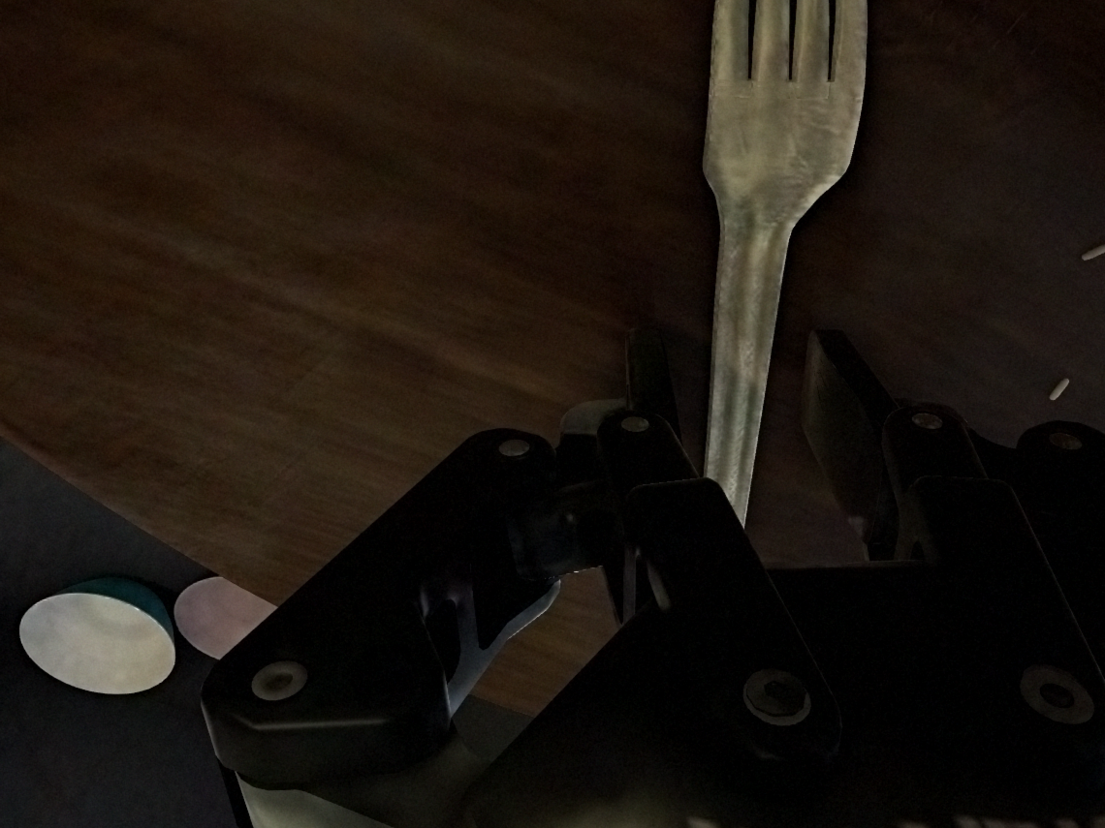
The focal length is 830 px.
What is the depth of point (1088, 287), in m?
0.18
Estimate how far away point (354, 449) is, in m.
0.19
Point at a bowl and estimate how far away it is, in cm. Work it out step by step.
Pixel: (88, 628)
Edge pixels: (30, 657), (170, 622)
Size in the image = √((170 - 30)² + (657 - 622)²) = 144 px
Physical size ≈ 17.7 cm
Distance = focal length × physical size / size in the image = 830 × 17.7 / 144 = 102.0 cm
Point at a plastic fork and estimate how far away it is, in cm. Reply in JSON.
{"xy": [770, 167], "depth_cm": 14.4}
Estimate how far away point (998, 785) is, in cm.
7.3
